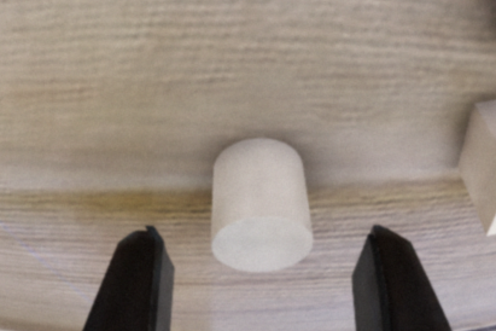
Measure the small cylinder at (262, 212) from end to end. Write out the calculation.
Physical size ≈ 4.0 cm
Edge pixels: (262, 137), (262, 271)
Size in pixels = 271 − 137 = 134 px
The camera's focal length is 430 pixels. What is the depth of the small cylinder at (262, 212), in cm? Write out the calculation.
Distance from the camera = focal length × physical size / size in pixels = 430 × 4.0 / 134 = 12.8 cm
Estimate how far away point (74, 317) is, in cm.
22.9
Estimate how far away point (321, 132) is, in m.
0.13
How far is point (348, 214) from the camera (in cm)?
15.6
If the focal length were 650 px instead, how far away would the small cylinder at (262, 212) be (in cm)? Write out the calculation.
Distance from the camera = focal length × physical size / size in pixels = 650 × 4.0 / 134 = 19.4 cm
